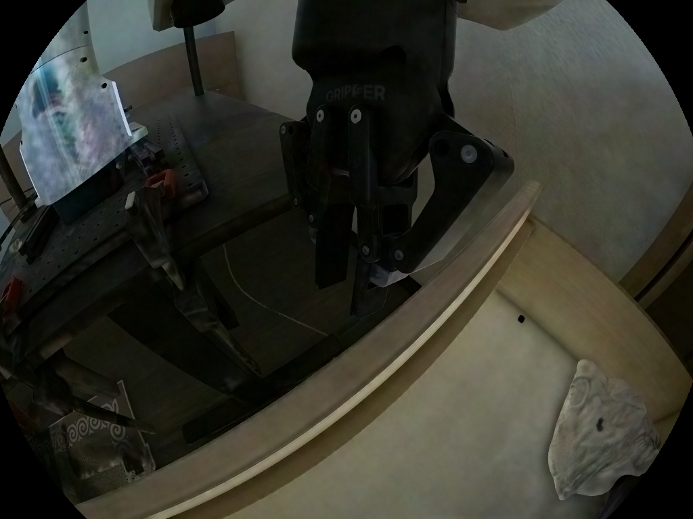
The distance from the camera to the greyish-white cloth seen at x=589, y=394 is 18.2 centimetres.
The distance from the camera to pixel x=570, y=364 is 25.2 centimetres.
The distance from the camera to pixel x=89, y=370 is 16.6 centimetres.
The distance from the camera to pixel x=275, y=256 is 108.5 centimetres.
